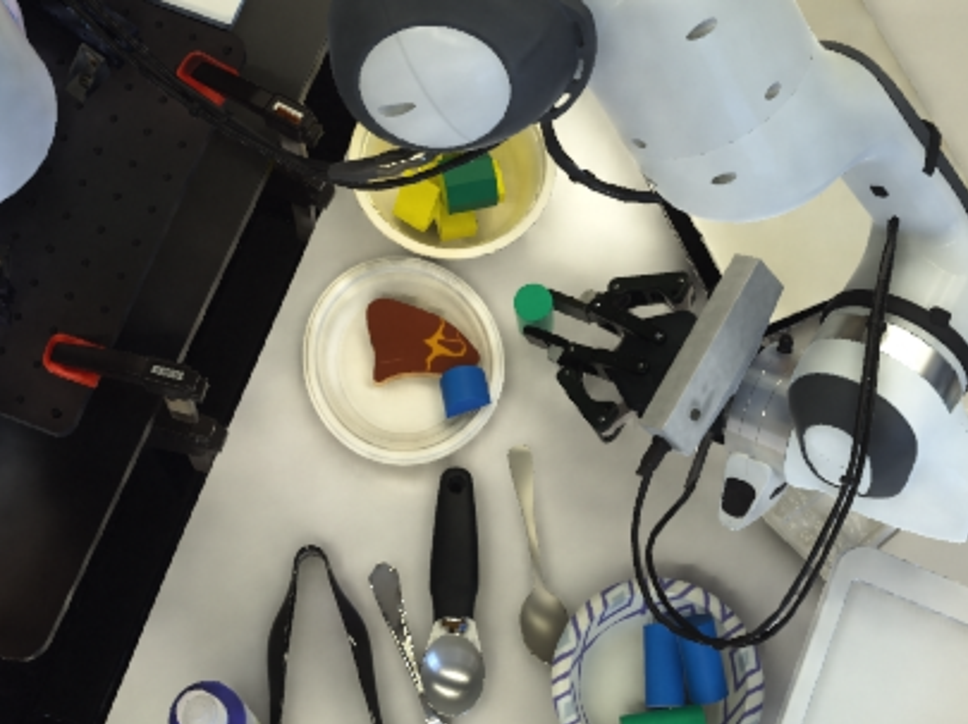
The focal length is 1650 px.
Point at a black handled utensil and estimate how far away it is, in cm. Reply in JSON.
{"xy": [443, 684], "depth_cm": 119.0}
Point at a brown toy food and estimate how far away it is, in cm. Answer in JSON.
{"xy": [412, 340], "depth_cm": 124.2}
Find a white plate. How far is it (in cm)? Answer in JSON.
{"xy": [395, 431], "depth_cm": 124.0}
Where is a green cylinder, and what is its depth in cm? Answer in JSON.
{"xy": [531, 295], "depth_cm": 119.8}
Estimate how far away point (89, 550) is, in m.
1.064
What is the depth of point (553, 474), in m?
1.239
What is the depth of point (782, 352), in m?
1.104
